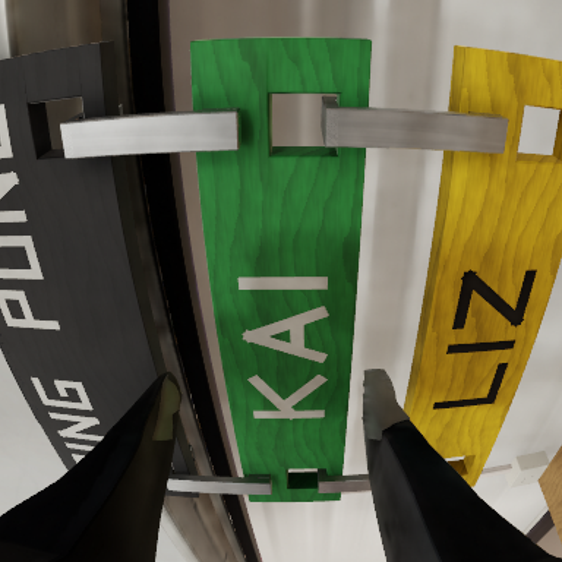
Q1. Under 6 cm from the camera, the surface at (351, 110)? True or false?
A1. False.

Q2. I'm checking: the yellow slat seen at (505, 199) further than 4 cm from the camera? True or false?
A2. True.

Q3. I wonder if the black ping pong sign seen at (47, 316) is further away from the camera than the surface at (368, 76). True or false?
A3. True.

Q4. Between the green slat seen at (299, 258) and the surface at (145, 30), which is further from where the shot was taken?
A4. The surface at (145, 30).

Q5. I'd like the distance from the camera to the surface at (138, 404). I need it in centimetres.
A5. 9.3 cm.

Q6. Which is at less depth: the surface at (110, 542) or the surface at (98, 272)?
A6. The surface at (110, 542).

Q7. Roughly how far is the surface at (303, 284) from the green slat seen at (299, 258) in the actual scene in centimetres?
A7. 0.7 cm.

